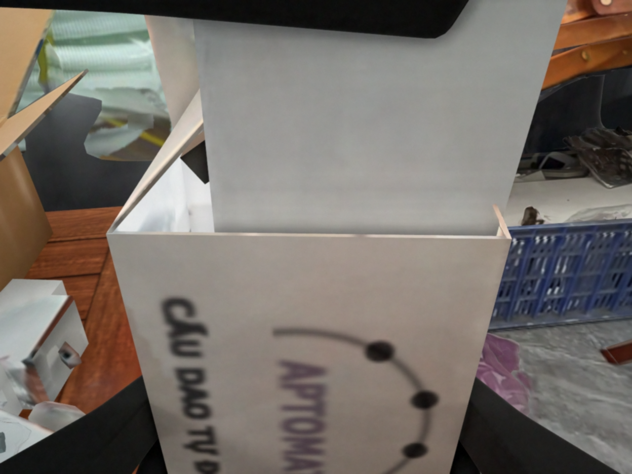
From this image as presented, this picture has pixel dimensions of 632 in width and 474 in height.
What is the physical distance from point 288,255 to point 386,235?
14 millimetres

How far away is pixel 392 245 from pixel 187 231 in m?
0.053

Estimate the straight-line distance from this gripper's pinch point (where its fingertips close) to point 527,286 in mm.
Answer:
955

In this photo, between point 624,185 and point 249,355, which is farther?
point 624,185

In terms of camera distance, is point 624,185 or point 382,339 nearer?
point 382,339

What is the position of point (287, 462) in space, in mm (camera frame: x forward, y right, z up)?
(93, -5, -42)

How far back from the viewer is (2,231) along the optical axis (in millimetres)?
293

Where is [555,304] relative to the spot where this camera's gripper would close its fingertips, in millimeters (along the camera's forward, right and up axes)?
(899, 494, -109)

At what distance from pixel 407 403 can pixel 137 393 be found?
0.153 feet

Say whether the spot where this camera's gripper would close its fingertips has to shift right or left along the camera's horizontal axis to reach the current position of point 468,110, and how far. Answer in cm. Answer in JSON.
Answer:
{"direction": "right", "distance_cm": 1.9}

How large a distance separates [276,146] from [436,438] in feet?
0.199

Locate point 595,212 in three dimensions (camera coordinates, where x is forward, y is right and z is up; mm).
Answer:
(1027, 582, 51)

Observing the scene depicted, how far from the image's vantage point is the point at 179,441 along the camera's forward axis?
9.0 cm

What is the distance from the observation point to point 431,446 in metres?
0.090

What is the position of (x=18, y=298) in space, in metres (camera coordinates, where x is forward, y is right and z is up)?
(0.249, -0.150, -0.031)

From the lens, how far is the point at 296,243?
6.6 centimetres

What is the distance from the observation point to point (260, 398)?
0.273ft

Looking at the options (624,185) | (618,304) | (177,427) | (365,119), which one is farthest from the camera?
(624,185)

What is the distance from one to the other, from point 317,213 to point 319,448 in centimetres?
4.8

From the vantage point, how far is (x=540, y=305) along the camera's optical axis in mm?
1011

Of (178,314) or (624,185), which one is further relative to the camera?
(624,185)

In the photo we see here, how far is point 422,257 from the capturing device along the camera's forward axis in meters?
0.067

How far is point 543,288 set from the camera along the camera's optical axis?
98.3cm

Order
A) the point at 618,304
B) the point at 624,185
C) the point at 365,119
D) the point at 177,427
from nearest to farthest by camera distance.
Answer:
1. the point at 365,119
2. the point at 177,427
3. the point at 618,304
4. the point at 624,185

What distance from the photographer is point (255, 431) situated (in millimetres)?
88

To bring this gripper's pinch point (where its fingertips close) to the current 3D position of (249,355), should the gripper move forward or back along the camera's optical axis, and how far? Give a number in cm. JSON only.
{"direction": "back", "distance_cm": 3.9}
